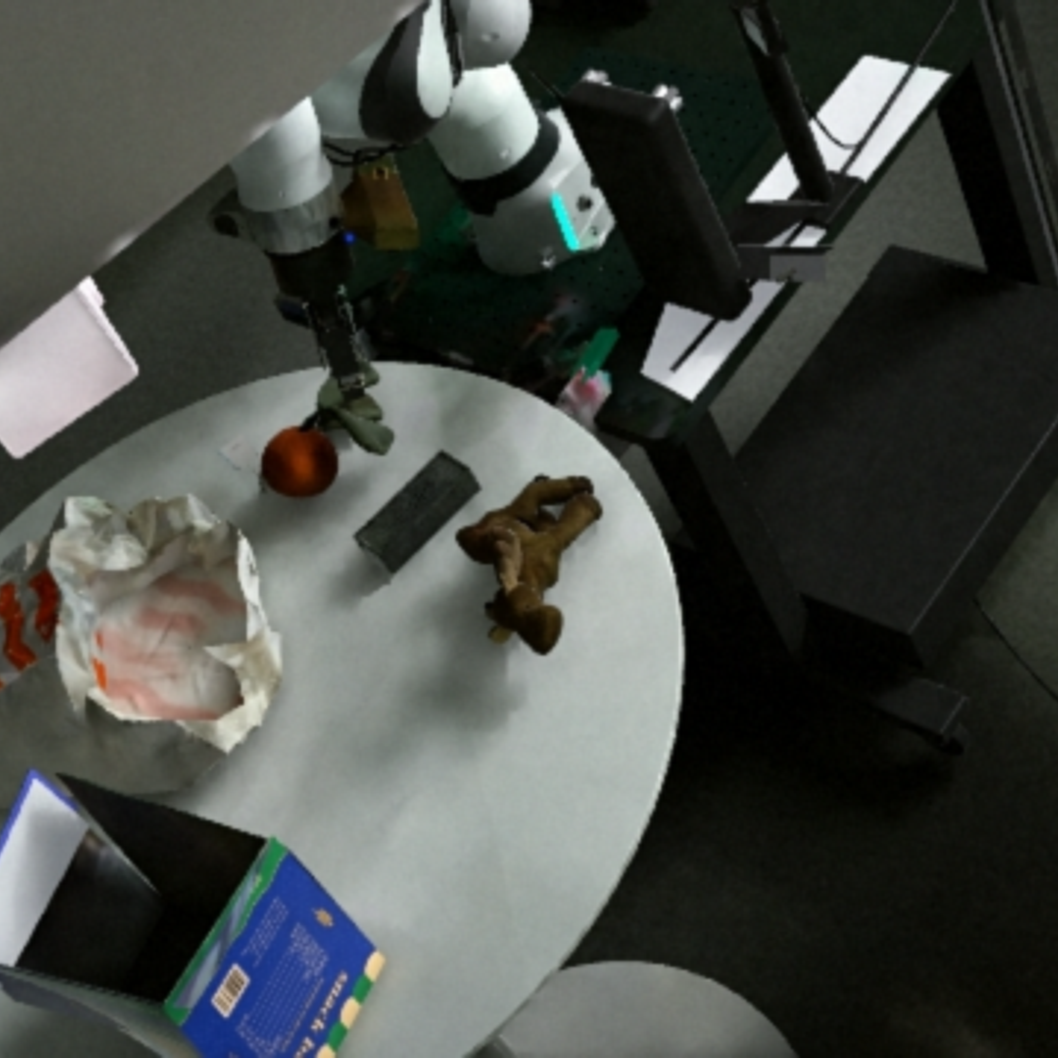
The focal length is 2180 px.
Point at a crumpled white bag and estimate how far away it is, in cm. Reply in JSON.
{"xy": [124, 721], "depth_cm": 205.2}
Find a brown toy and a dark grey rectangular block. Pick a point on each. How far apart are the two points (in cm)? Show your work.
Brown toy: pixel (506, 542), depth ≈ 194.8 cm
Dark grey rectangular block: pixel (409, 536), depth ≈ 209.8 cm
Difference across the image ≈ 7.8 cm
Depth difference = 209.8 − 194.8 = 15.0 cm
Distance = √(difference across the image² + depth difference²) = √(7.8² + 15.0²) = 16.9 cm
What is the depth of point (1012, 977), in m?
2.739
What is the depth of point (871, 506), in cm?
300.3
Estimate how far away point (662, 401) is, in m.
2.215
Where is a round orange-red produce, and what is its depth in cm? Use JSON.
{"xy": [289, 465], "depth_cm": 217.5}
